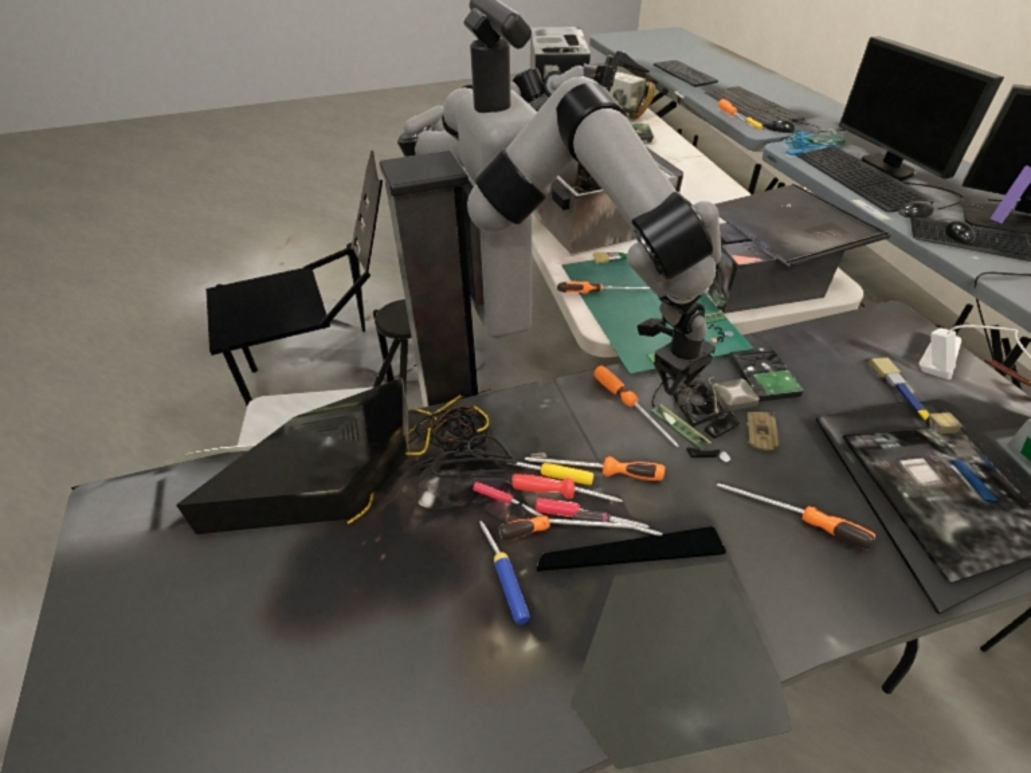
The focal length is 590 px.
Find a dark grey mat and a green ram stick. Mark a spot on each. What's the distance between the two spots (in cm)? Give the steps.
Dark grey mat: at (670, 697), depth: about 82.6 cm
Green ram stick: at (674, 423), depth: about 120.0 cm
Difference across the image: about 37.6 cm
Depth difference = 120.0 - 82.6 = 37.4 cm
Straight-line distance = sqrt(difference across the image^2 + depth difference^2) = sqrt(37.6^2 + 37.4^2) = 53.0 cm
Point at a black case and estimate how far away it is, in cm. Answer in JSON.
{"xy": [278, 473], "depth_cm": 101.4}
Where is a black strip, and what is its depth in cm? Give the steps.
Location: (591, 556)
Edge pixels: (541, 556), (720, 540)
Span in the image = sqrt((720 - 541)^2 + (556 - 540)^2) = 180 px
Actual span: about 30.6 cm
Depth = focal length * actual span / span in the image = 590 * 30.6 / 180 = 100.3 cm
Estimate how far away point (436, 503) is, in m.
1.06
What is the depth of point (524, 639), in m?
0.89
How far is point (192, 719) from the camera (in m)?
0.81
